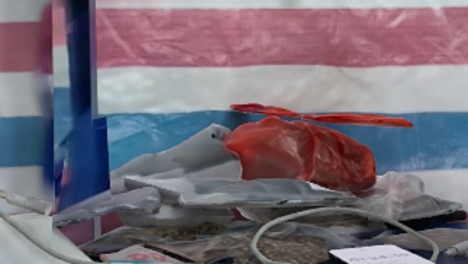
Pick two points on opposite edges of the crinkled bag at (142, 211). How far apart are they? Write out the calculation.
Physical size ≈ 3.9 cm
Opposite edges: (142, 188), (142, 227)
Size in pixels = 227 - 188 = 39 px
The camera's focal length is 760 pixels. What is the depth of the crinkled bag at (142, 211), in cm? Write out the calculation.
Distance from the camera = focal length · physical size / size in pixels = 760 · 3.9 / 39 = 76.0 cm
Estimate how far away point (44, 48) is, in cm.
92.5
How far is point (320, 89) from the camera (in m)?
0.956
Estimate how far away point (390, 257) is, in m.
0.662
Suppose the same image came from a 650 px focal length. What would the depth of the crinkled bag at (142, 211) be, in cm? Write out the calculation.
Distance from the camera = focal length · physical size / size in pixels = 650 · 3.9 / 39 = 65.0 cm
